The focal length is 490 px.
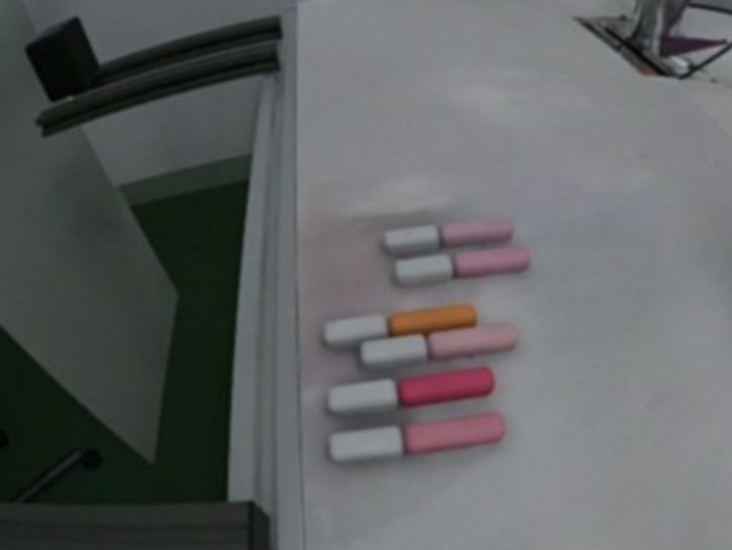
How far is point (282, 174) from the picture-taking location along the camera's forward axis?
0.399 metres

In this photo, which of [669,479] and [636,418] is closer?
[669,479]

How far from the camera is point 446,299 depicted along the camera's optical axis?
0.937ft

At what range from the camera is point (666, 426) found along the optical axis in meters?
0.215

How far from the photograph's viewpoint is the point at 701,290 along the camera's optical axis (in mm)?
271

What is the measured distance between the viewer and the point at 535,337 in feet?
0.857

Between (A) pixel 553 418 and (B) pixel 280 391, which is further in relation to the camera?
(B) pixel 280 391

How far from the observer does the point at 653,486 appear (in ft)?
0.640

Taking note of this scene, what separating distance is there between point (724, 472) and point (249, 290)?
30.5cm

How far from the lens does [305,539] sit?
19.8 cm

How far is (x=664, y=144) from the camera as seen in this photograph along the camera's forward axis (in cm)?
38.3

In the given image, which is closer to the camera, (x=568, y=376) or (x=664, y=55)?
(x=568, y=376)

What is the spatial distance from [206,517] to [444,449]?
114mm

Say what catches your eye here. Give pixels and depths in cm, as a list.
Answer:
- highlighter (457, 340): 24.9 cm

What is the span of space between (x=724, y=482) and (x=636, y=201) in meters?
0.216

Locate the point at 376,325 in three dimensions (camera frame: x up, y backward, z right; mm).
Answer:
(-27, -260, 6)

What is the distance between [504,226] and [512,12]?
50.4 centimetres

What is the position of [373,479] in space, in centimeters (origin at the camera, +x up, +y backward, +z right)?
(-9.6, -21.6, 0.4)
